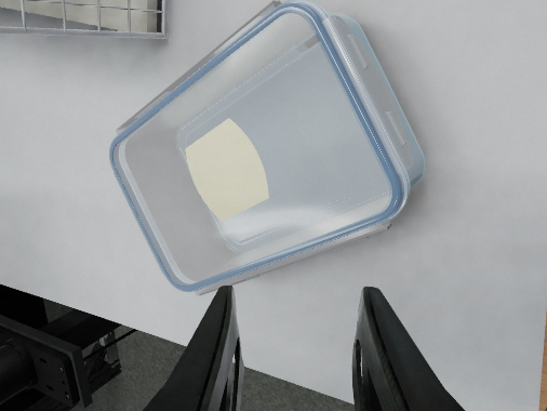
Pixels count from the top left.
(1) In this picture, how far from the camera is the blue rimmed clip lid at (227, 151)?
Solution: approximately 0.26 metres
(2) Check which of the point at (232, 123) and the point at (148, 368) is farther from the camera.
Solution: the point at (148, 368)
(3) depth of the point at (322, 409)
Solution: approximately 1.26 metres
